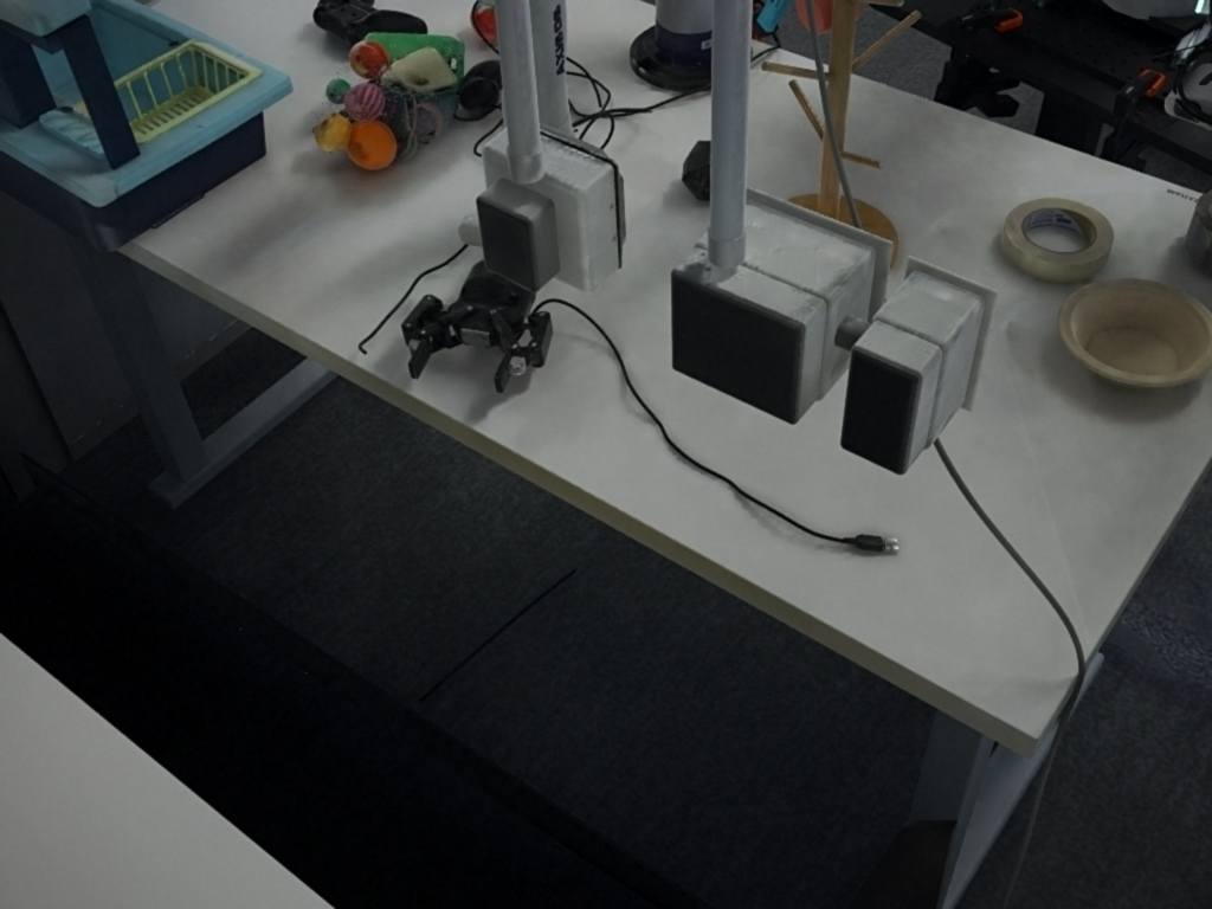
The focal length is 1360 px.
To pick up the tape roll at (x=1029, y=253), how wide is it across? 11 cm
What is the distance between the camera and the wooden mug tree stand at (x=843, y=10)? 131 cm
